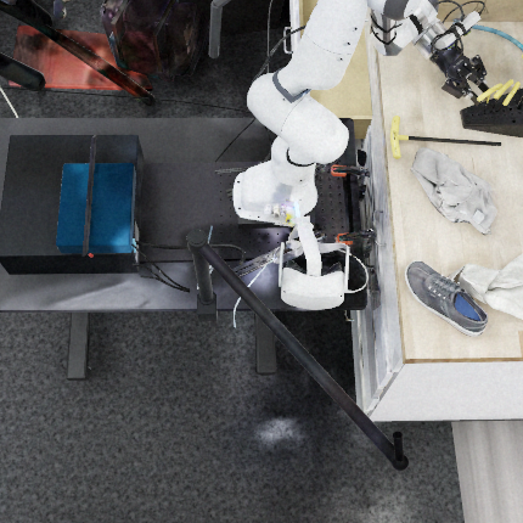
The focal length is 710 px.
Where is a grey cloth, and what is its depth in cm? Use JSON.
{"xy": [457, 190], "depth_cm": 179.0}
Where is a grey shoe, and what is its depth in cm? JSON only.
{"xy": [429, 282], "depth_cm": 169.3}
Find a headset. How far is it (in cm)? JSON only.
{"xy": [322, 288], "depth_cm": 176.1}
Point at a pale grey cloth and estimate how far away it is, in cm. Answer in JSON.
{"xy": [515, 284], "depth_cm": 170.4}
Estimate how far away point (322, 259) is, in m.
1.885
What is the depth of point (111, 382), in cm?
251.3
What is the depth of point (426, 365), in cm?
181.4
